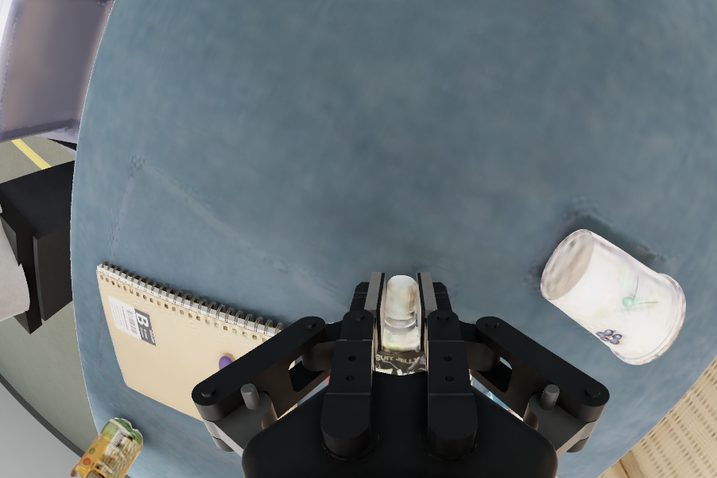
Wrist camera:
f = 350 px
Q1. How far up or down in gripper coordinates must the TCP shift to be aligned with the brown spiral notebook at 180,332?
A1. 8.0 cm down

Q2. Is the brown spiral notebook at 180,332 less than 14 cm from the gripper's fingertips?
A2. Nope

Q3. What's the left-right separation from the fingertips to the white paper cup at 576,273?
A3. 10.9 cm right

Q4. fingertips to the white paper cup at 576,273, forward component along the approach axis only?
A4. 2.8 cm

